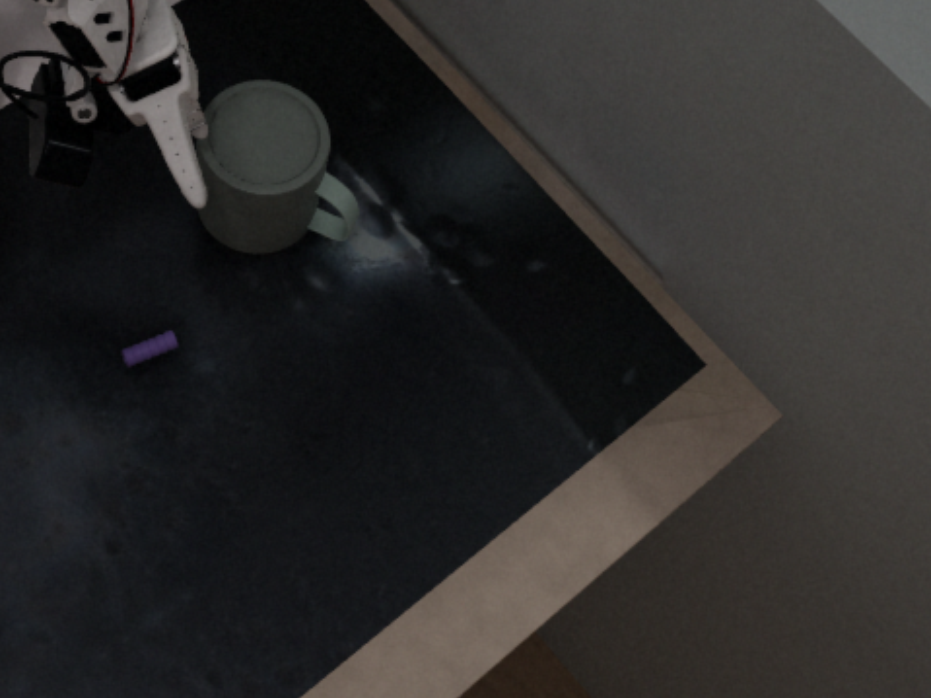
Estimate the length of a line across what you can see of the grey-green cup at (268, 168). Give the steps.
Actual span: about 12.3 cm
Edge pixels: (249, 81), (286, 250)
Span in the image = sqrt((286 - 249)^2 + (250 - 81)^2) = 173 px
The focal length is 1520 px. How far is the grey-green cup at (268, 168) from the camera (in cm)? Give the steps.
Depth = focal length * actual span / span in the image = 1520 * 12.3 / 173 = 108.1 cm
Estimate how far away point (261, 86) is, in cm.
101.5
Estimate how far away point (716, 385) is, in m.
1.070
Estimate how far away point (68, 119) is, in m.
0.872
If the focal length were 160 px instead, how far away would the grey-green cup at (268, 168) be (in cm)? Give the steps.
Depth = focal length * actual span / span in the image = 160 * 12.3 / 173 = 11.4 cm
